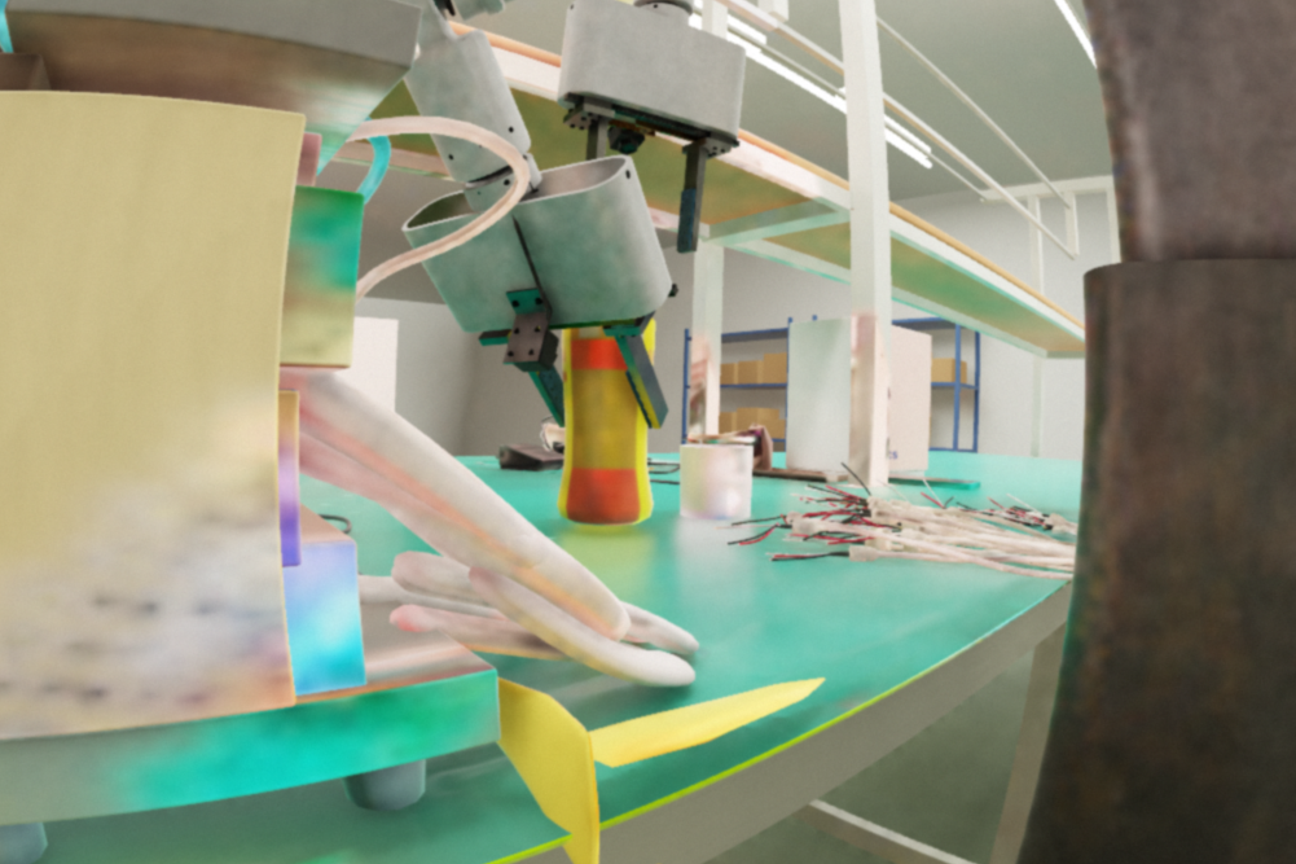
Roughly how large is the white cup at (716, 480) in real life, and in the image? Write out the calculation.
Physical span ≈ 6.3 cm
Endpoints: (716, 444), (716, 520)
Apparent span = 520 - 444 = 76 px
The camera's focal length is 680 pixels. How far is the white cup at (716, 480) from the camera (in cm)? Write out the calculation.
Depth = focal length * physical span / apparent span = 680 * 6.3 / 76 = 56.4 cm
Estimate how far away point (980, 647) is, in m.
0.28
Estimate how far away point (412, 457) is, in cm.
11.6
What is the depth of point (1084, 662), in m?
0.14
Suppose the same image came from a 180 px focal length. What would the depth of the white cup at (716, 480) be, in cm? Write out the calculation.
Depth = focal length * physical span / apparent span = 180 * 6.3 / 76 = 14.9 cm
